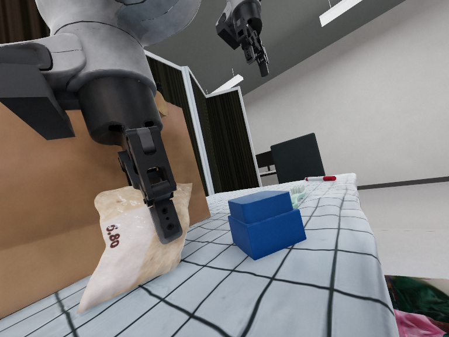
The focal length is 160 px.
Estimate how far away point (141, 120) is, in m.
0.163
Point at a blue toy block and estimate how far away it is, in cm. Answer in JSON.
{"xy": [268, 217], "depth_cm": 16.2}
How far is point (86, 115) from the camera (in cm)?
15.8
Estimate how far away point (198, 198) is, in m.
0.385
